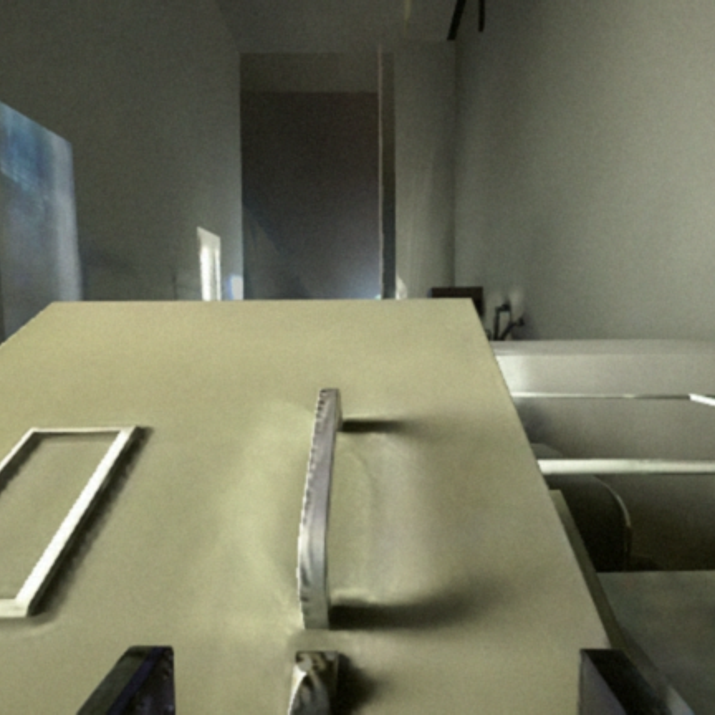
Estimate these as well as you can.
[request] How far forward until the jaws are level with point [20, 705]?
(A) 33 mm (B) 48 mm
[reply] (A) 33 mm
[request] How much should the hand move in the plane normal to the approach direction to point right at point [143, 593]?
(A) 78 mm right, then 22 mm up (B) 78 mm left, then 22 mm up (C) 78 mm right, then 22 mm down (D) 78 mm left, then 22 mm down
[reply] (D) 78 mm left, then 22 mm down
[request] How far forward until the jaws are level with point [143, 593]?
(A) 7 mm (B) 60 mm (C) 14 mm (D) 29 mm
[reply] (B) 60 mm
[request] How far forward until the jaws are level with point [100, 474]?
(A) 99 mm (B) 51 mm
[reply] (A) 99 mm
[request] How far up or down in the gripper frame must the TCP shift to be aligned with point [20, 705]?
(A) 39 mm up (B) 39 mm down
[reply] (B) 39 mm down
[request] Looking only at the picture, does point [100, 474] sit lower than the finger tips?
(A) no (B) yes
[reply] (A) no
